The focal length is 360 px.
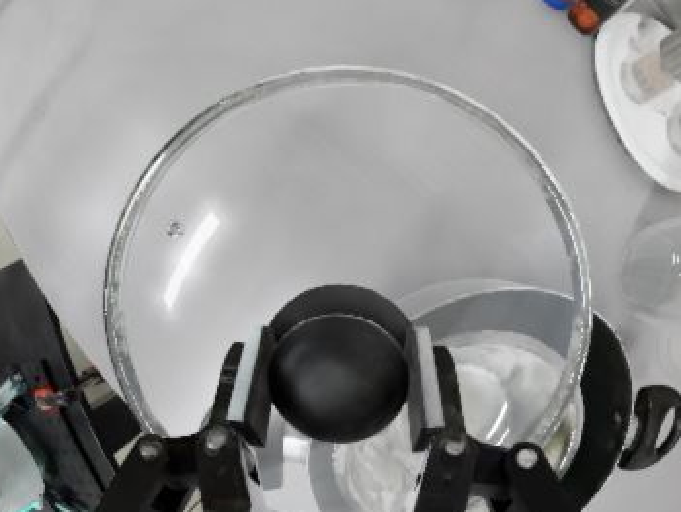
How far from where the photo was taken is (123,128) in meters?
0.316

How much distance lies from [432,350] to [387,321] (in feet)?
0.078

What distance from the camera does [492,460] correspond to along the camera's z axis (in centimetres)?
8.0

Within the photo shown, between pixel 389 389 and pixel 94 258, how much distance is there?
13.83 inches

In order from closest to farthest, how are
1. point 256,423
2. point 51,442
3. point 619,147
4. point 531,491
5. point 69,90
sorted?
point 531,491, point 256,423, point 619,147, point 69,90, point 51,442

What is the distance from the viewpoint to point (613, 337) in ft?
0.652

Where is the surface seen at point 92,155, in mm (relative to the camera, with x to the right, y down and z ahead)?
(-272, -100, 320)

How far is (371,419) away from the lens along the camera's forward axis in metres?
0.106

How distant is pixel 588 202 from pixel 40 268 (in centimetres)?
60.6

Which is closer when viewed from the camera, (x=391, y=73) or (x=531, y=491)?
(x=531, y=491)

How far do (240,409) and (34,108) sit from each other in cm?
49.2

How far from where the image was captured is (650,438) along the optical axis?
19.3 cm

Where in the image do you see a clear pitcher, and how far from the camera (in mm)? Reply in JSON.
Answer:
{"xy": [678, 274], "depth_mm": 200}

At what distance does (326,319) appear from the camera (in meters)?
0.110

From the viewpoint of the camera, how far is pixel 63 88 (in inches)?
12.61

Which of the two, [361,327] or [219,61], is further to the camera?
[219,61]

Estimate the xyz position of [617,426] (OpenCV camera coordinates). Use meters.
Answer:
(0.218, 0.147, 0.210)

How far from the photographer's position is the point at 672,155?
0.282 meters
